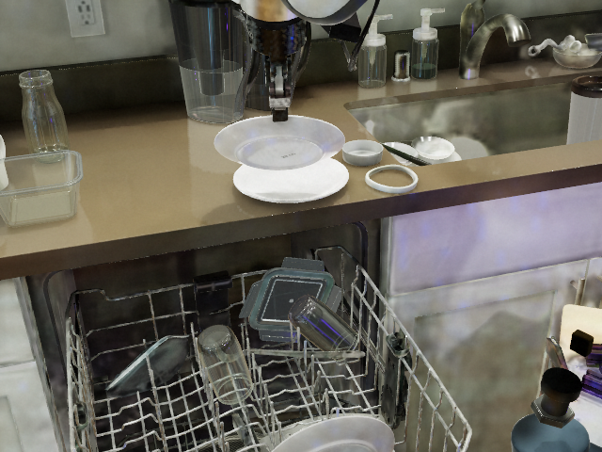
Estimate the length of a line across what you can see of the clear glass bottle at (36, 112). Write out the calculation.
Real span ≈ 7.3 cm
Edges: (21, 116), (61, 108)
Span in the image = √((61 − 21)² + (116 − 108)²) = 41 px
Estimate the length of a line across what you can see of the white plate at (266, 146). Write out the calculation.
Real span ≈ 19.8 cm
Edges: (214, 142), (345, 142)
Span in the image = 345 − 214 = 131 px
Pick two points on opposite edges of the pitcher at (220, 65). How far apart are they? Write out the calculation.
Real span ≈ 23.9 cm
Edges: (211, 8), (230, 122)
Span in the image = √((230 − 211)² + (122 − 8)²) = 116 px
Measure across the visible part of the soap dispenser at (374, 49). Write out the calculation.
Real span ≈ 16.5 cm
Edges: (370, 87), (378, 15)
Span in the image = √((378 − 370)² + (87 − 15)²) = 72 px
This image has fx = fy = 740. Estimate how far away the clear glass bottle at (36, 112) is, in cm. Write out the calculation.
Distance from the camera = focal length × real span ÷ span in the image = 740 × 7.3 ÷ 41 = 131.8 cm
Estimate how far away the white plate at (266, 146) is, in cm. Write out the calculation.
Distance from the camera = focal length × real span ÷ span in the image = 740 × 19.8 ÷ 131 = 111.8 cm
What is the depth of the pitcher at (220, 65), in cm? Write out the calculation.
Distance from the camera = focal length × real span ÷ span in the image = 740 × 23.9 ÷ 116 = 152.5 cm
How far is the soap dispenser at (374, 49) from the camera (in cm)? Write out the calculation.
Distance from the camera = focal length × real span ÷ span in the image = 740 × 16.5 ÷ 72 = 169.6 cm
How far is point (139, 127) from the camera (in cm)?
155.8
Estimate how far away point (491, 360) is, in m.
1.515
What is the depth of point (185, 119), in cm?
159.5
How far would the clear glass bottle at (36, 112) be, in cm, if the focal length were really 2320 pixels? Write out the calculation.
Distance from the camera = focal length × real span ÷ span in the image = 2320 × 7.3 ÷ 41 = 413.1 cm
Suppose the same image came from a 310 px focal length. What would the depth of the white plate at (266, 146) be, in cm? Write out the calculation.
Distance from the camera = focal length × real span ÷ span in the image = 310 × 19.8 ÷ 131 = 46.9 cm
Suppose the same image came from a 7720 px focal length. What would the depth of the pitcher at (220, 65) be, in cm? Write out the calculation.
Distance from the camera = focal length × real span ÷ span in the image = 7720 × 23.9 ÷ 116 = 1590.6 cm
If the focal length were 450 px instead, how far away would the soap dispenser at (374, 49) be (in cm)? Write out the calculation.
Distance from the camera = focal length × real span ÷ span in the image = 450 × 16.5 ÷ 72 = 103.1 cm
